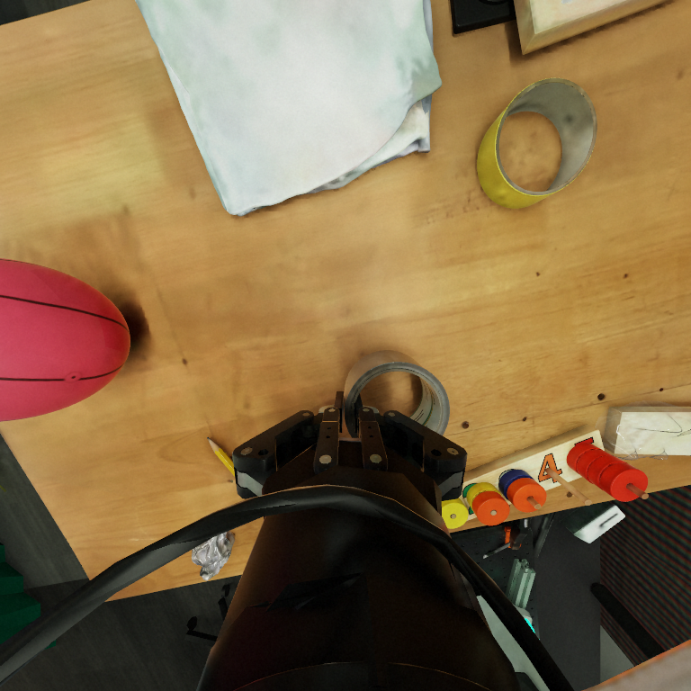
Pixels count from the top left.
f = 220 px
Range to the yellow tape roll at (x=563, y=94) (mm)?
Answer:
175 millimeters
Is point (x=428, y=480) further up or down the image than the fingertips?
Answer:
Down
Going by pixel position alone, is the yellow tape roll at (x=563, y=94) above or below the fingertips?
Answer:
Above
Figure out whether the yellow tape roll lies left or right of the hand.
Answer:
Right
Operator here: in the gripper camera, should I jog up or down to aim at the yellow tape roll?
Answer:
Up
